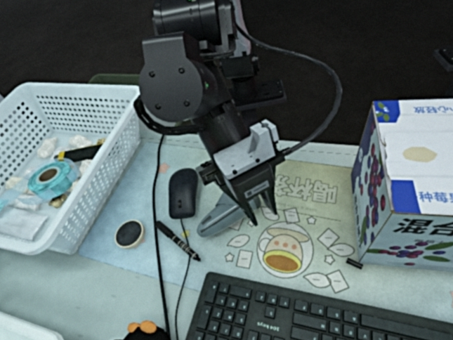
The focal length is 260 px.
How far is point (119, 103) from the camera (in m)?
0.649
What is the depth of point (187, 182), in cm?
54.9
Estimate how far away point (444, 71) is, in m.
1.696
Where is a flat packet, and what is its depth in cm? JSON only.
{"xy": [11, 220], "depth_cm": 60.1}
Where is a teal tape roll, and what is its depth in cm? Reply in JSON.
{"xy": [52, 180], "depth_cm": 59.7}
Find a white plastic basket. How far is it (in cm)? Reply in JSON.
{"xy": [53, 232], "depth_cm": 42.6}
